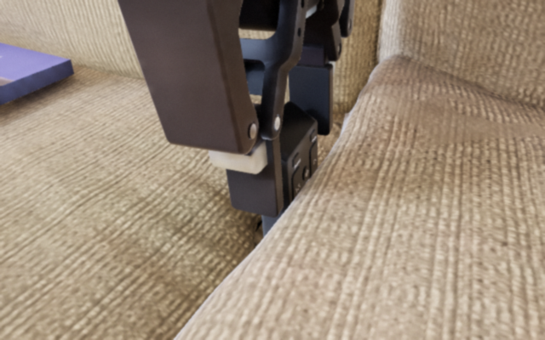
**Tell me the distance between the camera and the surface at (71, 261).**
171 mm

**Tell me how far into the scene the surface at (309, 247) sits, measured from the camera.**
138 mm

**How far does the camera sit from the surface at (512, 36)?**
211 mm

